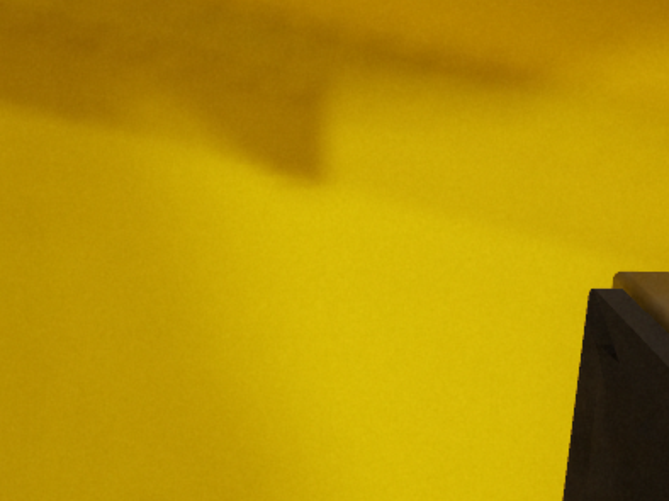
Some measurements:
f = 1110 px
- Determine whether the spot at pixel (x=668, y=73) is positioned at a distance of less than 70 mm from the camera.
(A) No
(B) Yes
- A
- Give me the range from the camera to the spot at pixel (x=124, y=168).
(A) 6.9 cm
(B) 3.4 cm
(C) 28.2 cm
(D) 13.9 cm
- D
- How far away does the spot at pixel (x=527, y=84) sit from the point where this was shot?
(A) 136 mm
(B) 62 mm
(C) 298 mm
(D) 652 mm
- A
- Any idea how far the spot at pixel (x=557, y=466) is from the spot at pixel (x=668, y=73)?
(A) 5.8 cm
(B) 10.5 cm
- A
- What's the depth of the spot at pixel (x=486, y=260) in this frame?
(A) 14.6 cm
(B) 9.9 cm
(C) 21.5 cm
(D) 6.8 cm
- A
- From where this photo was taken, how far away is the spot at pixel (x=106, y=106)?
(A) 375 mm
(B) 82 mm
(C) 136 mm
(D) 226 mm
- C
